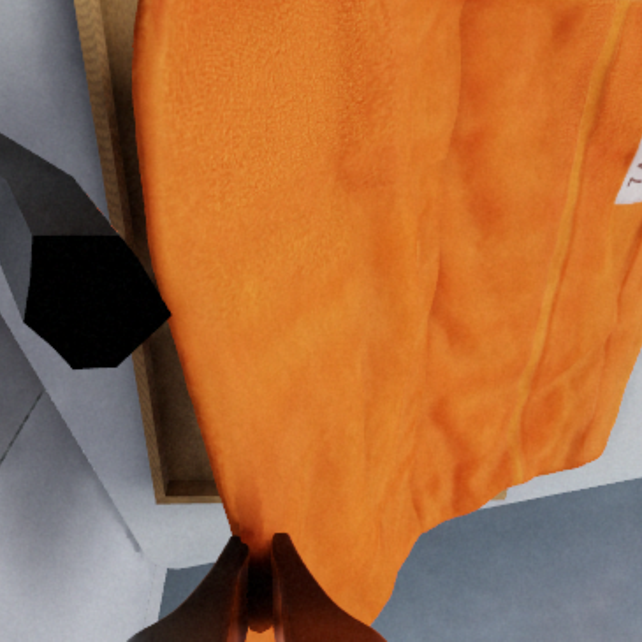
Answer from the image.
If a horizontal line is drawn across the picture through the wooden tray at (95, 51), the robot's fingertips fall below it.
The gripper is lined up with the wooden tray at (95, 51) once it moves 8.5 cm to the left and 19.4 cm up.
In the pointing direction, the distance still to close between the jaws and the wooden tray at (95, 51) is 13.8 cm.
